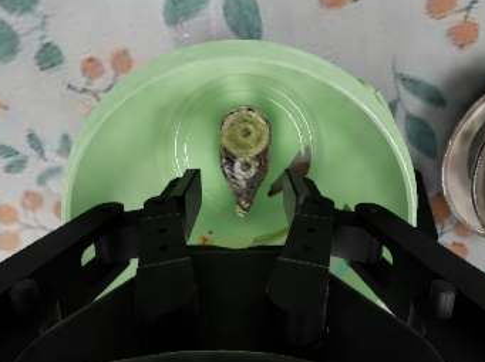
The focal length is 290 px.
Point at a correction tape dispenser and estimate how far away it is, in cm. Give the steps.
Location: (236, 149)
Edge pixels: (241, 218), (247, 105)
Span in the image = sqrt((247 - 241)^2 + (218 - 105)^2) = 113 px
Physical span: about 8.8 cm
Depth = focal length * physical span / span in the image = 290 * 8.8 / 113 = 22.6 cm
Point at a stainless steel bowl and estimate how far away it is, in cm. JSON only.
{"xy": [480, 156], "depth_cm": 18.3}
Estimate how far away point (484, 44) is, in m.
0.212
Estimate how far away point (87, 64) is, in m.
0.213
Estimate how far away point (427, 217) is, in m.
0.238
